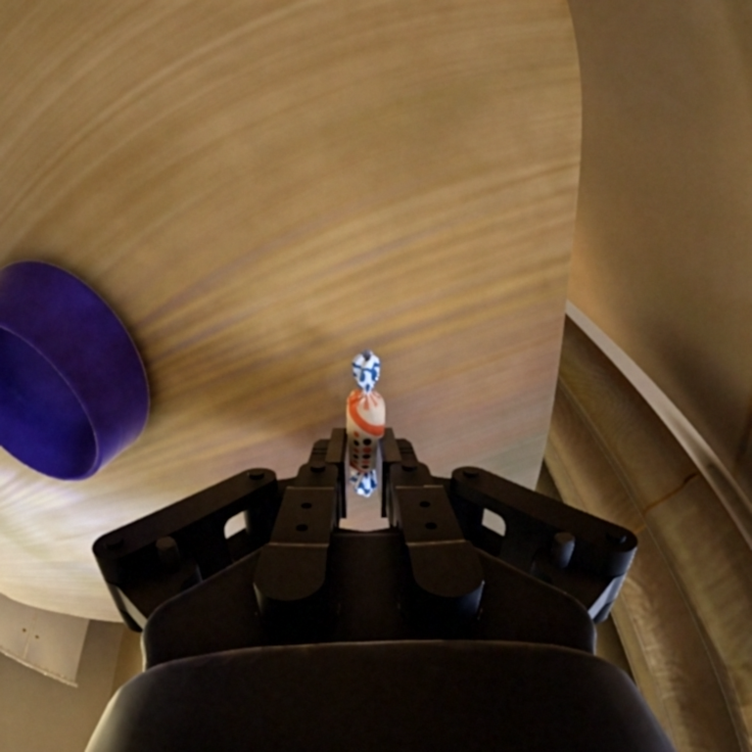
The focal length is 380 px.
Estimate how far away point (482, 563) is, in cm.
6.9
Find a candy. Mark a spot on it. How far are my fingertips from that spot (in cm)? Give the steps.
Where the fingertips would meet: at (362, 456), depth ≈ 15.2 cm
Candy: at (365, 399), depth ≈ 13.5 cm
Forward = object depth − fingertip depth = 13.5 − 15.2 = -1.7 cm
Right of the fingertips ≈ 0.2 cm
Down from the fingertips ≈ -2.4 cm
Distance = √(forward² + right² + down²) = √((-1.7)² + 0.2² + (-2.4)²) = 2.9 cm
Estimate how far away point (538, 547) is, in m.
0.083
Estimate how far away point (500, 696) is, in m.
0.019
